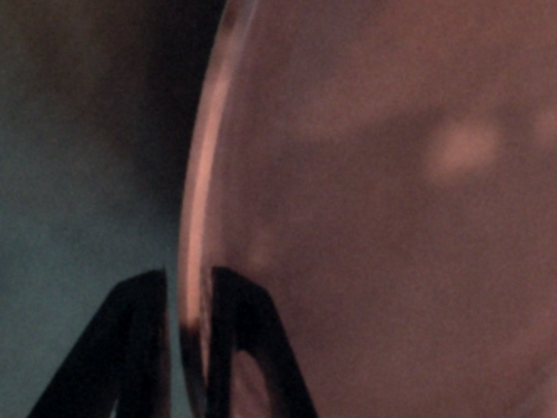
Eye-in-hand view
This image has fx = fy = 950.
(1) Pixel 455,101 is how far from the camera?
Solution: 18.1 cm
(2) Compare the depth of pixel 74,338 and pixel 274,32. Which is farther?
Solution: pixel 74,338
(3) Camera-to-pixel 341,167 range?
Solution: 16.8 cm
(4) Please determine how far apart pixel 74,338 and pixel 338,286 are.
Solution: 6.4 cm
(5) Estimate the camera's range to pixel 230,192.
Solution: 15.1 cm
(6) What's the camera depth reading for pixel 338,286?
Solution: 18.0 cm
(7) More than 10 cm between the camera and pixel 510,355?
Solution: yes
